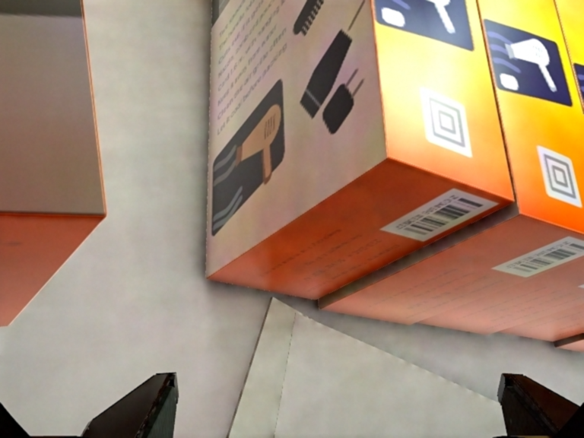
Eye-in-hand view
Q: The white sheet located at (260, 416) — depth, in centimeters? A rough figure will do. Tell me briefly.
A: 27 cm, roughly.
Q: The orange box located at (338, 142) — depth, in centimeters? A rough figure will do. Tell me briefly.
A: 22 cm, roughly.
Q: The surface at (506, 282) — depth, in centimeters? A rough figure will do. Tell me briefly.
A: 28 cm, roughly.
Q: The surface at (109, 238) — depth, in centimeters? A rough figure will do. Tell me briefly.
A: 26 cm, roughly.
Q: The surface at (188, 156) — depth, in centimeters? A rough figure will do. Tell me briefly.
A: 30 cm, roughly.
